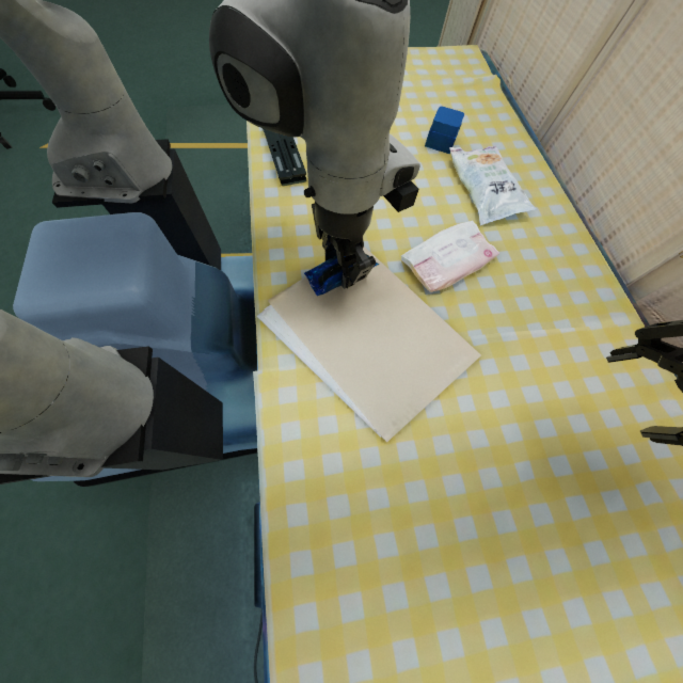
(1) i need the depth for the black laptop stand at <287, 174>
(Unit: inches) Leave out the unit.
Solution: 24.9
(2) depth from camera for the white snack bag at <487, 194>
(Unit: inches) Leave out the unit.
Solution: 24.5
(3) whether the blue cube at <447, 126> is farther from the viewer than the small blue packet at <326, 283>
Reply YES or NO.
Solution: YES
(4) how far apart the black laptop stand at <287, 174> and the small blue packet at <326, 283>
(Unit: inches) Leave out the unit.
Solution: 11.8
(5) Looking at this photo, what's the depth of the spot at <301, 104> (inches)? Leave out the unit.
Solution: 10.3
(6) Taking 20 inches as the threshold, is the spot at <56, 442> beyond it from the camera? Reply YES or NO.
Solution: NO
